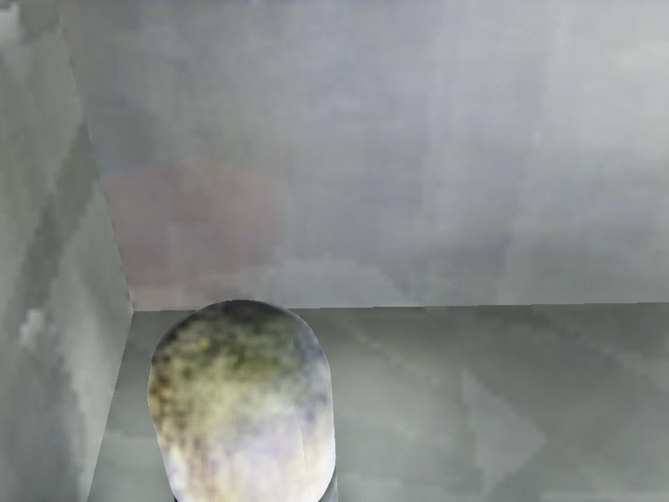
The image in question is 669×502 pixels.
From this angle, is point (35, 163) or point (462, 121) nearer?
point (35, 163)

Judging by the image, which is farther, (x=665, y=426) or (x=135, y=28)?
(x=665, y=426)

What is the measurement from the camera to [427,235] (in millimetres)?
252

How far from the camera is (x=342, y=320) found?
268 millimetres

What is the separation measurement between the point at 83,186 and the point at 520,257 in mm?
118

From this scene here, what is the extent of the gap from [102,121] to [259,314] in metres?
0.085

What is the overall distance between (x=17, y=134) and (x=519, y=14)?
111mm

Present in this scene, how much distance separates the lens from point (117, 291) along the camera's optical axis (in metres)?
0.256

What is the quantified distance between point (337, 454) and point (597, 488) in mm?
64

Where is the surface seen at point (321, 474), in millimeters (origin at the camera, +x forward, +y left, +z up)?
(179, 2, -43)

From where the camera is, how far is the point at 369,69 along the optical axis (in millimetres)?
218

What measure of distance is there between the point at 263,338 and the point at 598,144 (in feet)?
0.365

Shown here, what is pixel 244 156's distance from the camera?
0.236 metres

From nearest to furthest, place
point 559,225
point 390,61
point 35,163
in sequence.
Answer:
point 35,163
point 390,61
point 559,225

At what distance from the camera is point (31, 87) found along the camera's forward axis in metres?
0.193

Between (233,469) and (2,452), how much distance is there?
0.149 feet

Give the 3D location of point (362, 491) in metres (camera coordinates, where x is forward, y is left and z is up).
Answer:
(0.225, -0.007, -0.058)

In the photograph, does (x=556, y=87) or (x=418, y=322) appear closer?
(x=556, y=87)

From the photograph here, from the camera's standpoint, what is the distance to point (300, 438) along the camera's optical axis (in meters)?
0.165

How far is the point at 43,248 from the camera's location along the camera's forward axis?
7.81 inches

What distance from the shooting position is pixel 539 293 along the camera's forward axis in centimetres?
26.6

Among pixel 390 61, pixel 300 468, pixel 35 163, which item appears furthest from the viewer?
pixel 390 61

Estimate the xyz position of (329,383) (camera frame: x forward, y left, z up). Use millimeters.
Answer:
(173, 1, -25)
